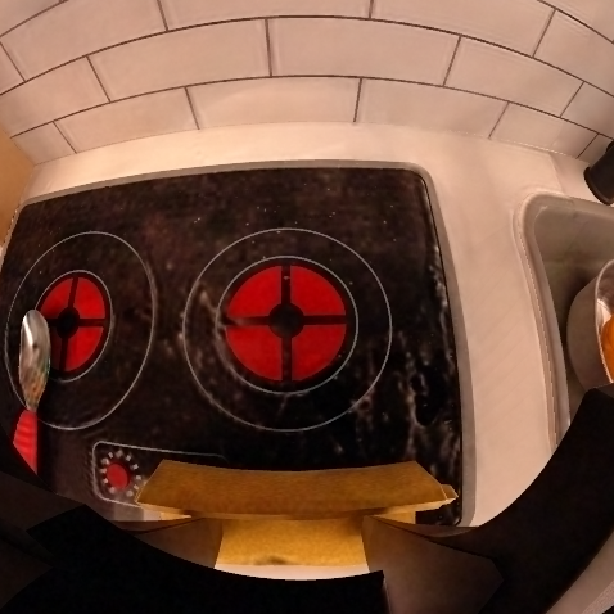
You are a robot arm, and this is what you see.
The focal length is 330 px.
1. What depth would a depth sensor at the camera report for the spot at pixel (127, 202) (centimetres)? A rough figure will do. Reply in plain English.
The spot at pixel (127, 202) sits about 16 centimeters away.
2. What depth would a depth sensor at the camera report for the spoon located at (26, 428) (centimetres)? A rough figure will do. Reply in plain English.
I'd estimate 11 centimeters.
3. how far away is the spot at pixel (400, 558) from the camera in this shot
Use centimetres. A rough figure will do. Reply in plain English.
Somewhere near 7 centimeters.
4. Which of the two, the spot at pixel (370, 522) or the spot at pixel (341, 84), is further from the camera? Reply in plain English.
The spot at pixel (341, 84) is farther.
5. I'd like to know the distance between the yellow cloth located at (308, 531) and the spot at pixel (127, 202). Use centimetres. A rough figure will do. Reply in plain English.
I'd say 19 centimeters.
6. Depth reading at the yellow cloth located at (308, 531) (centimetres)? A rough figure will do. Reply in plain English.
11 centimeters, roughly.
7. Compute the depth difference, the spot at pixel (567, 194) minus the spot at pixel (215, 441). Use centimetres. A rough figure will do. Reply in plain English.
My estimate is 5 centimeters.
8. Is the spot at pixel (387, 98) less than 30 centimeters away from where the picture was taken? True or false?
True.
